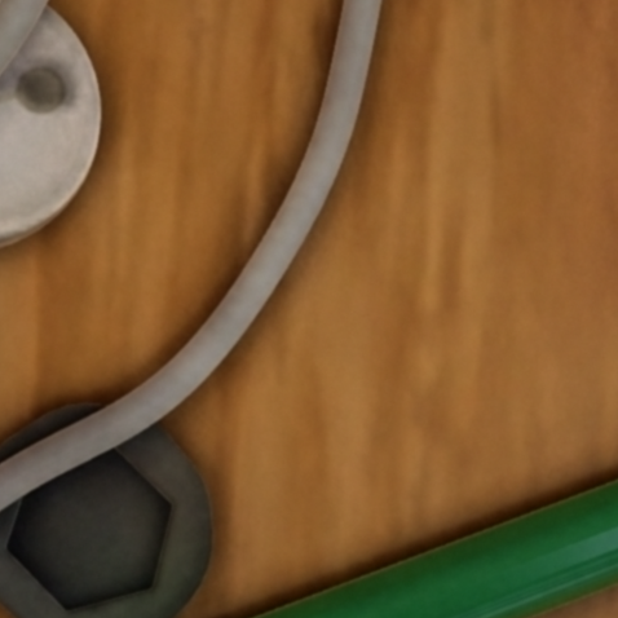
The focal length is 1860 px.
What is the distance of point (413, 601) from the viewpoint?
0.202 meters

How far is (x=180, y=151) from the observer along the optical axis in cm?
21.4

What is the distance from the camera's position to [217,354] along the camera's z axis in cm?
20.0

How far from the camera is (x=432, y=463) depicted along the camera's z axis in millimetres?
215

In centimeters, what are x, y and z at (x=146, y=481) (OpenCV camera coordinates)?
(-1.8, 1.9, 20.6)

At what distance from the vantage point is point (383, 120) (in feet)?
0.715

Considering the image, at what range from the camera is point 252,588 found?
0.210 meters

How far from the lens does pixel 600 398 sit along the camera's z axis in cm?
21.8

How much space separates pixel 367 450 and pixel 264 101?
0.042 m

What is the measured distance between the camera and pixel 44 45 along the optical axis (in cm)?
20.7

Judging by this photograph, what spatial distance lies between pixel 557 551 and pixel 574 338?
1.08 inches

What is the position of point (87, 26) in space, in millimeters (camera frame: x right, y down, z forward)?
(-26, -33, 214)

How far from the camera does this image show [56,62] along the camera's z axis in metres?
0.207

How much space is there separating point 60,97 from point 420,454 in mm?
58

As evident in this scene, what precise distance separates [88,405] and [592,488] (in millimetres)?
60

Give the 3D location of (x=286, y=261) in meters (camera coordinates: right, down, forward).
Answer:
(-0.002, -0.005, 0.205)
